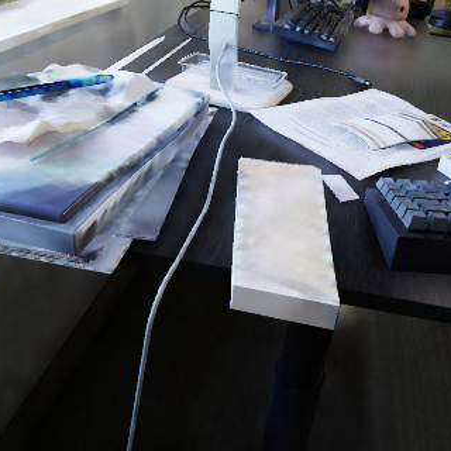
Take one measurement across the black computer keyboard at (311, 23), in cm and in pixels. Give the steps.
Actual span ≈ 16.2 cm
Edges: (282, 18), (346, 29)
Span in the image = √((346 - 282)² + (29 - 18)²) = 65 px
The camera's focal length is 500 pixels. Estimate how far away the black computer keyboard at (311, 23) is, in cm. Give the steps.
Depth = focal length × actual span / span in the image = 500 × 16.2 / 65 = 124.6 cm
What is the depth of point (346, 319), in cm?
145.3
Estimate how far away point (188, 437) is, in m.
1.07
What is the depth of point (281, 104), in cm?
77.3
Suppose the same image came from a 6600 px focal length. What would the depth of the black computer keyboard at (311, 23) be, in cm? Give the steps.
Depth = focal length × actual span / span in the image = 6600 × 16.2 / 65 = 1644.9 cm
